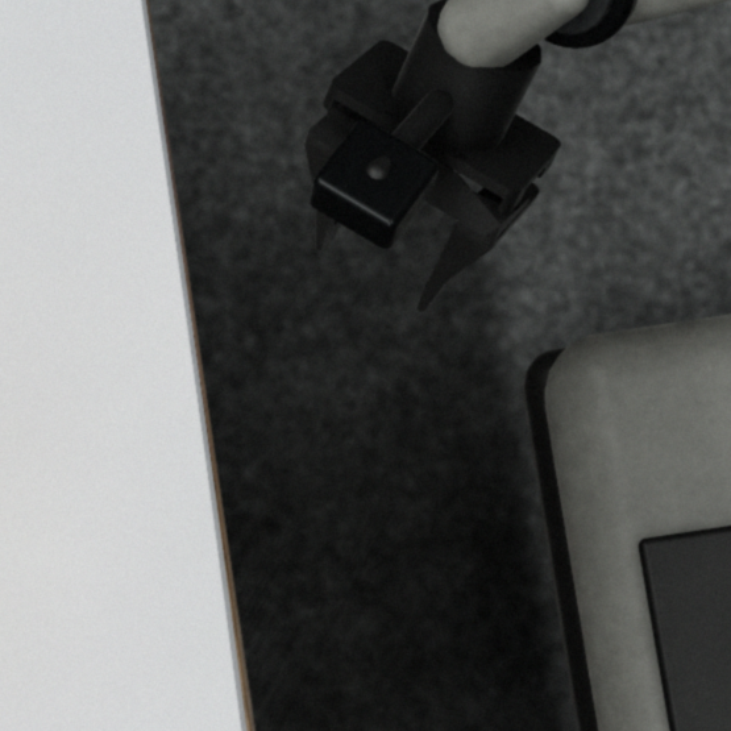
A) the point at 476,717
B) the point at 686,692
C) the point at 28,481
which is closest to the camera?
the point at 28,481

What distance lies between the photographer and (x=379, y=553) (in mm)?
1406

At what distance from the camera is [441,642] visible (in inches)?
54.88

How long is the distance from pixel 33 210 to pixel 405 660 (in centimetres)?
65.5

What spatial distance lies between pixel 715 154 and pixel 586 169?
96 millimetres

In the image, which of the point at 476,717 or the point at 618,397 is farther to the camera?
the point at 476,717

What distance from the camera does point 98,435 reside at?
80.1 centimetres

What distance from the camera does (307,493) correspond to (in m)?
1.42

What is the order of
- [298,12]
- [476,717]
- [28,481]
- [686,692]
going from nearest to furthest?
[28,481]
[686,692]
[476,717]
[298,12]

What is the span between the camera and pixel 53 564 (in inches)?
31.16

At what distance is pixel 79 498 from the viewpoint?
2.612 ft

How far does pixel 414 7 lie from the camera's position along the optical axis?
1481 mm

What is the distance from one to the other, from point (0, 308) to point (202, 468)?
0.349ft

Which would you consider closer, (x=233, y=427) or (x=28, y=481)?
(x=28, y=481)

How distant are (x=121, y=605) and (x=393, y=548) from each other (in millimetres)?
631

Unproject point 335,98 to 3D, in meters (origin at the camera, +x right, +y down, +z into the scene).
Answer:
(-0.014, -0.123, 0.915)

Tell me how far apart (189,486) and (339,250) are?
668 mm

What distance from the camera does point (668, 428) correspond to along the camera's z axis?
122.5 centimetres

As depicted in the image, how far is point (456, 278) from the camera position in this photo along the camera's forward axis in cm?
144.2

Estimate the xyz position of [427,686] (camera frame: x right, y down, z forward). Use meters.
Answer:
(0.043, 0.225, 1.388)

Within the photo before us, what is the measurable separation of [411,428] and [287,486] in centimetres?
9.8

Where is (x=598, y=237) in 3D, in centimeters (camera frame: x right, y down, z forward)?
(17.0, -9.3, 144.5)

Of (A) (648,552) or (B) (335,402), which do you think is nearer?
(A) (648,552)
